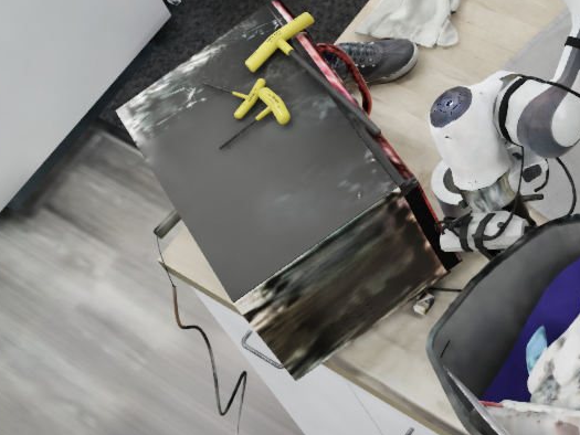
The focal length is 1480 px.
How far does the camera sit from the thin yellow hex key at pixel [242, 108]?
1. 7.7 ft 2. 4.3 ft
1
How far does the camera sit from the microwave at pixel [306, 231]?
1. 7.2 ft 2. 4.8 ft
1
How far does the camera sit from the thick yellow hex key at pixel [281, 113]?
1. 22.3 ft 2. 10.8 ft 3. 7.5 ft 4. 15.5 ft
3
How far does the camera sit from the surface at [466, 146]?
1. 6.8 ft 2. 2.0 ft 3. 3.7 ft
1
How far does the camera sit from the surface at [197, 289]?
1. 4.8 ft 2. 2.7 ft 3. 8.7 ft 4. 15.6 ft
3
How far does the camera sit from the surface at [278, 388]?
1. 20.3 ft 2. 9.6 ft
2
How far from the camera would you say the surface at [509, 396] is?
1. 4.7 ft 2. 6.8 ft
2
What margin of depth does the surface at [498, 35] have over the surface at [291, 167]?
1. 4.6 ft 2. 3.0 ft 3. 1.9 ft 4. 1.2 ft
4
